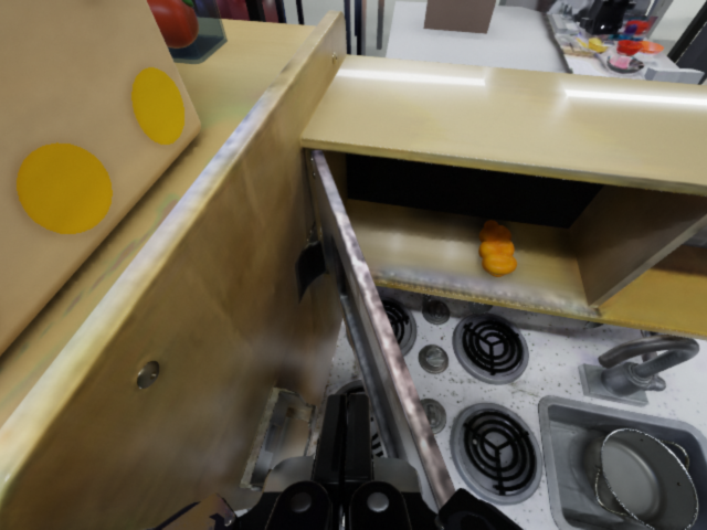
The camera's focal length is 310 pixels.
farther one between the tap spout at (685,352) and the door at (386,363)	tap spout
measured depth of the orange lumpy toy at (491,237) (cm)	36.8
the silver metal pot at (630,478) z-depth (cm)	49.5
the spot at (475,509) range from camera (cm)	6.2
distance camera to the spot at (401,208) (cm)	43.3
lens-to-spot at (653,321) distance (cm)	32.5
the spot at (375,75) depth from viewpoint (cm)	28.7
